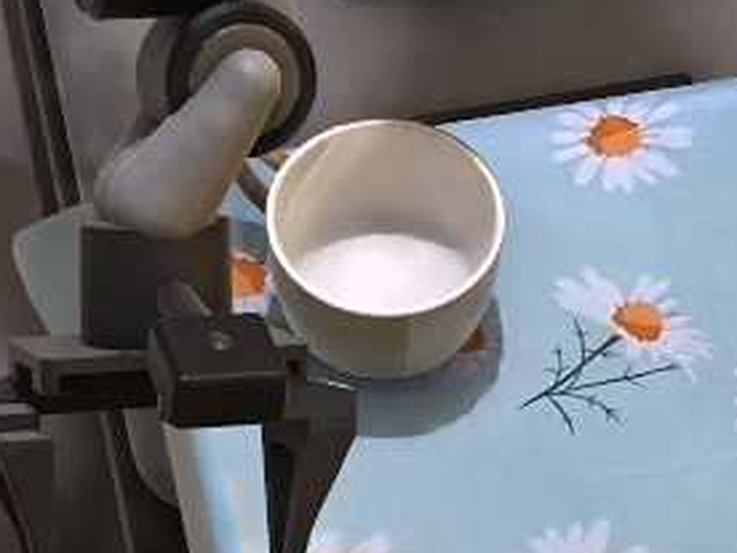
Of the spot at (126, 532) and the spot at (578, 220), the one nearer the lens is the spot at (578, 220).
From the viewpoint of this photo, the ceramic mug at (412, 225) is 6.5 feet away.
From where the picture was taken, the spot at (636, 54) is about 8.0 feet away.
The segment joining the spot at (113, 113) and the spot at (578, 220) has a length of 1.6 feet.
